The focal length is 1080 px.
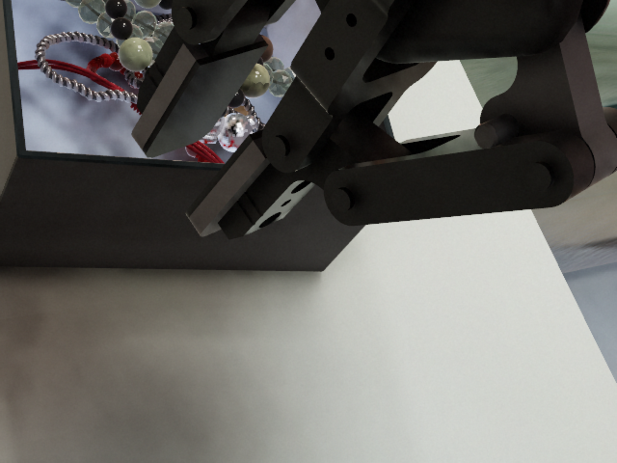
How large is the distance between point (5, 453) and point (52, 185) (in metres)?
0.074

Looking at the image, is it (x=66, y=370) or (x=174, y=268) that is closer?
(x=66, y=370)

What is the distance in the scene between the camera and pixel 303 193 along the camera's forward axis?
253mm

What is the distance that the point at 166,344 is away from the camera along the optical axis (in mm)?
327

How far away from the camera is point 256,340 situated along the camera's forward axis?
0.342 meters

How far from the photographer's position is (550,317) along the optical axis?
0.404m

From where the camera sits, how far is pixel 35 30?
359mm

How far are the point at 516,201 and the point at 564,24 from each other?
0.105 feet

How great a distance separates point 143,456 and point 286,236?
80mm

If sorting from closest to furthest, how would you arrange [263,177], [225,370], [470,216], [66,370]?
1. [263,177]
2. [66,370]
3. [225,370]
4. [470,216]

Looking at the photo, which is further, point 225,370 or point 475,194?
point 225,370

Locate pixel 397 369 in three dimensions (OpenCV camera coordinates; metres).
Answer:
(0.030, 0.046, 0.360)

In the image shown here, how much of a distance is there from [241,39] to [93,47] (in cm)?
13.6

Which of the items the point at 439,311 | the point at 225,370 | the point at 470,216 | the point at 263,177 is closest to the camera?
the point at 263,177

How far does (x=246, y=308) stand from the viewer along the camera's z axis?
1.136 feet

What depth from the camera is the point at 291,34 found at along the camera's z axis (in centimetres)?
38.8

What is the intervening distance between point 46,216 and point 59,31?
3.71 inches

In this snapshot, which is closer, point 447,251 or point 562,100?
point 562,100

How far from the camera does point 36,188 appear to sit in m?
0.282

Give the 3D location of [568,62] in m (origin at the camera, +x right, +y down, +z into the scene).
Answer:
(0.045, -0.029, 0.186)

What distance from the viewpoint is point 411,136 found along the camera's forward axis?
41.9cm

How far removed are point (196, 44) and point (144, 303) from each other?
4.43 inches

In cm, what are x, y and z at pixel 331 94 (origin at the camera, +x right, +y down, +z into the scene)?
(0.4, -2.6, 20.7)
